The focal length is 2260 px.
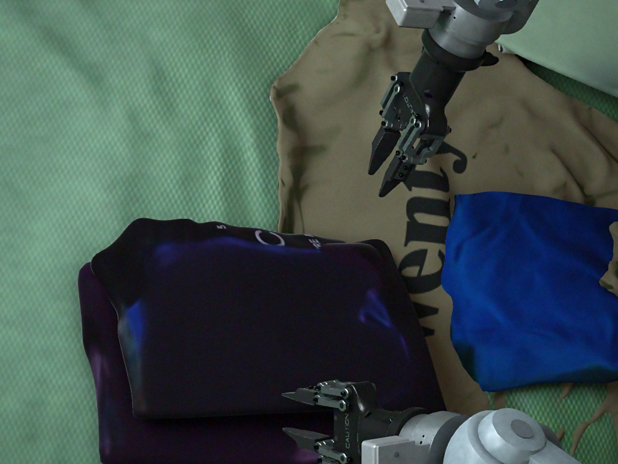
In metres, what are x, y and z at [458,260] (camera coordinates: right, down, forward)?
(0.167, 0.032, 2.510)

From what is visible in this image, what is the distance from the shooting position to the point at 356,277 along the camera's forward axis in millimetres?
2427

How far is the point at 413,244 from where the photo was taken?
2.516m

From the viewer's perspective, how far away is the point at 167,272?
7.682 feet

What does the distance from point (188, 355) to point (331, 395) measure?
17.6 centimetres

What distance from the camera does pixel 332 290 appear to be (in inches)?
94.50

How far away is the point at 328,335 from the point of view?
2.346 m

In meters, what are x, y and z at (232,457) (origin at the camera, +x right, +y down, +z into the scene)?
(-0.079, 0.230, 2.313)

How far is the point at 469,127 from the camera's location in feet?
8.481

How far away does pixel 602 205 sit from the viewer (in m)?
2.610

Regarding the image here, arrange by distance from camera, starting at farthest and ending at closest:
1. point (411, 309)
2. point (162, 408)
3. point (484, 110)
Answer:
point (484, 110) → point (411, 309) → point (162, 408)

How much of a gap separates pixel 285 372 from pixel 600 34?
0.624 m

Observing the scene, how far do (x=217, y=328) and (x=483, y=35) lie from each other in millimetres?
403

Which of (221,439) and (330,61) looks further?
(330,61)

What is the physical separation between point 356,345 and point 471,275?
222 mm

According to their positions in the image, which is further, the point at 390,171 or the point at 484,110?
the point at 484,110

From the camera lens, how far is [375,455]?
2026 mm

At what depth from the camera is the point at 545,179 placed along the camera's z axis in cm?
259.0

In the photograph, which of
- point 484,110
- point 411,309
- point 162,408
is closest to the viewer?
point 162,408

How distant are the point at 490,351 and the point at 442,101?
1.032 feet

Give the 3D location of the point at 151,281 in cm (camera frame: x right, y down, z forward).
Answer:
(-16.3, 5.1, 233.6)

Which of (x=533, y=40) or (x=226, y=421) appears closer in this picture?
(x=226, y=421)

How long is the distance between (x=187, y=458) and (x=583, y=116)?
0.665 metres
